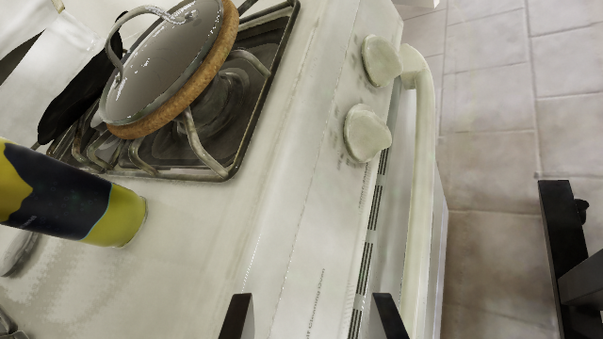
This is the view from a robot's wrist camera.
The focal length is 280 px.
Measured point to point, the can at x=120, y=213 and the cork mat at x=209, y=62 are 15.0 cm apart.
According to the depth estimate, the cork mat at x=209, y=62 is 23.2 cm from the camera.
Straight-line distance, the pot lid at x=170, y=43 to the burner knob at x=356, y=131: 19.2 cm.
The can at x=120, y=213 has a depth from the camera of 24.1 cm.
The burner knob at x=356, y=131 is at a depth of 24.6 cm.
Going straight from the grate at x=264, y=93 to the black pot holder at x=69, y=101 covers 36.5 cm.
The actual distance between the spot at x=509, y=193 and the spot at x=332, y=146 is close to 94.7 cm.
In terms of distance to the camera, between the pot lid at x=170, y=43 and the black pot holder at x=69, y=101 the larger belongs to the black pot holder.
